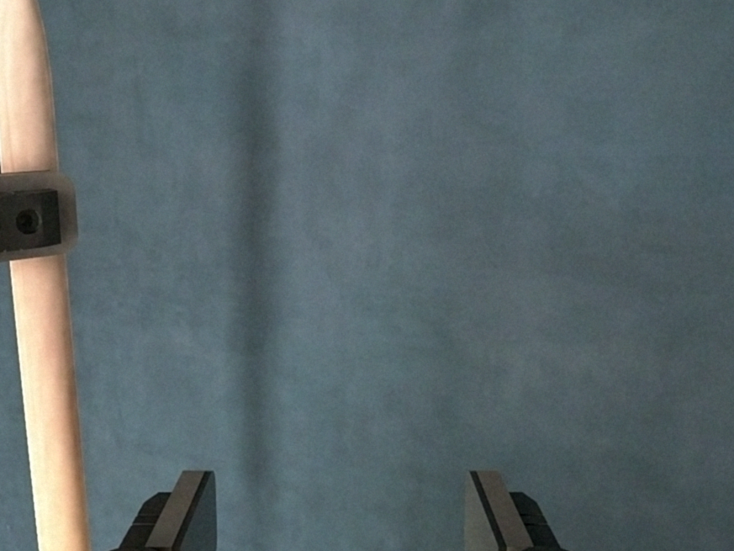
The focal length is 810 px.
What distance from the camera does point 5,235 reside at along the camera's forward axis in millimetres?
199

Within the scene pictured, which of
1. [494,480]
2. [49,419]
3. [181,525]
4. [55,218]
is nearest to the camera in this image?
[181,525]

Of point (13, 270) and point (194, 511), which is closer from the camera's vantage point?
point (194, 511)

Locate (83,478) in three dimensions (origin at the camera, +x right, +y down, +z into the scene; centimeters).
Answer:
(-8.5, 6.1, 24.2)

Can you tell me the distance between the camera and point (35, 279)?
0.22 m

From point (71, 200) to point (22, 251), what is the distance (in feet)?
0.06

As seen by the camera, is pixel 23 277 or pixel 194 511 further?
pixel 23 277

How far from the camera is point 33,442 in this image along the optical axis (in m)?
0.23

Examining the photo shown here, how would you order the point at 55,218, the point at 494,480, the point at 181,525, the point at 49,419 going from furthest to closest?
the point at 49,419
the point at 55,218
the point at 494,480
the point at 181,525

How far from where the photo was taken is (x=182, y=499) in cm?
16.8

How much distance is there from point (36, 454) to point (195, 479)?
0.08 m

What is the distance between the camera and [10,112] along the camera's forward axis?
0.21 metres

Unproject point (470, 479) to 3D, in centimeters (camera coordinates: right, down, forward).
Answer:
(2.3, 4.5, 18.1)

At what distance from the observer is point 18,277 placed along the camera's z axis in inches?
8.68

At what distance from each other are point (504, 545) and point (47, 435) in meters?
0.14

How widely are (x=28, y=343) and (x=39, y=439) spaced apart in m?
0.03

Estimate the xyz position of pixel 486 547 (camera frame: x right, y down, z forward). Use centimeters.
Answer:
(2.4, 5.4, 16.2)

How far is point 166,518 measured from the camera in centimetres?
15.9

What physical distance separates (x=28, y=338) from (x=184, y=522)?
0.309 ft

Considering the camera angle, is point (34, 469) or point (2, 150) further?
point (34, 469)

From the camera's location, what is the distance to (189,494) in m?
0.17

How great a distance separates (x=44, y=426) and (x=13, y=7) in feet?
0.38

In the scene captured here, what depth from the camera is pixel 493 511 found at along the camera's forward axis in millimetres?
164
